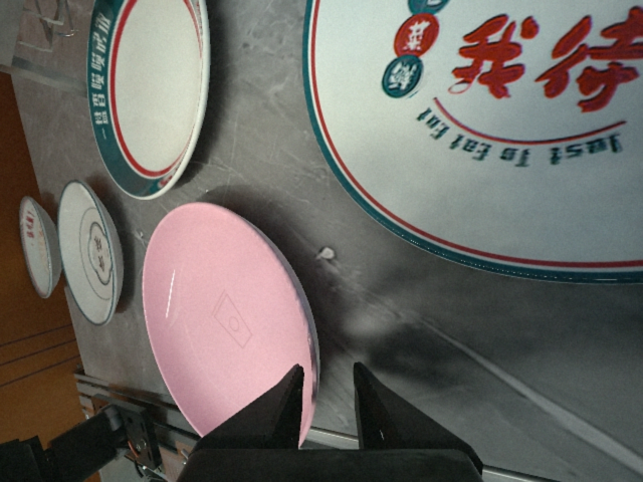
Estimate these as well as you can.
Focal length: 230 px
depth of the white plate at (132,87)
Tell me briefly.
Around 22.7 cm.
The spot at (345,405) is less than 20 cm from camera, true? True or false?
true
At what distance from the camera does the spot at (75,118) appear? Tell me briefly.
33.0 cm, roughly.
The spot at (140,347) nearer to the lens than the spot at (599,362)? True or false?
false
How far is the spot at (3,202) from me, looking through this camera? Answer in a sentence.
That's 48.0 cm.
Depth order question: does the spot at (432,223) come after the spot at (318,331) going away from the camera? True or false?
false
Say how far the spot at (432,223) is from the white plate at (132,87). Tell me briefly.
About 30.7 cm.
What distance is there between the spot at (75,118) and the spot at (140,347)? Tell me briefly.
Looks like 34.1 cm.
